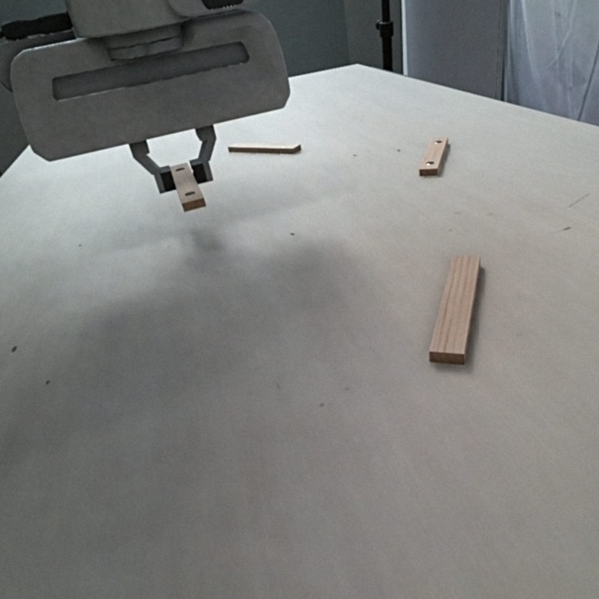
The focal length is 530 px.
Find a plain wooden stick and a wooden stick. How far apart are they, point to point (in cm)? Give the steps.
Plain wooden stick: pixel (465, 282), depth ~ 32.0 cm
Wooden stick: pixel (188, 194), depth ~ 41.5 cm
Difference across the image ~ 20.5 cm
Depth difference = 41.5 - 32.0 = 9.5 cm
Straight-line distance = sqrt(difference across the image**2 + depth difference**2) = sqrt(20.5**2 + 9.5**2) = 22.6 cm
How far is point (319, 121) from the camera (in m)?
0.77
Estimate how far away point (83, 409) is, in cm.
28.2
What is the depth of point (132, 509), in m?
0.22
